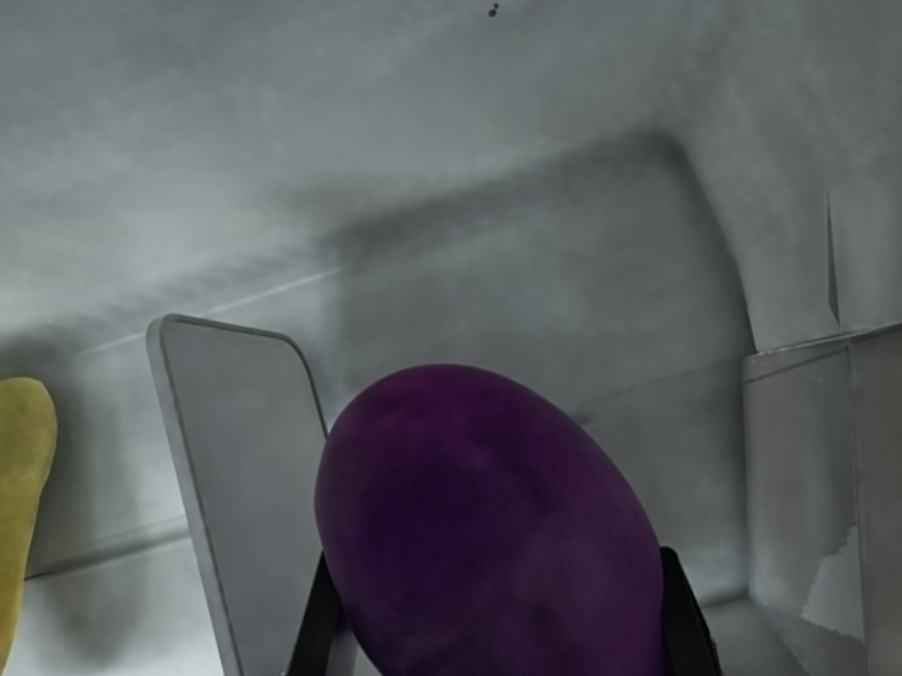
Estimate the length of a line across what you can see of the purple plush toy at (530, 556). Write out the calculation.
True size ≈ 5.8 cm
Opposite edges: (358, 642), (639, 502)
Size in pixels = √((639 − 358)² + (642 − 502)²) = 314 px
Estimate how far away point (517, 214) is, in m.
0.233
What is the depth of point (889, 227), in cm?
11.3
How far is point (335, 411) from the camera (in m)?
0.234
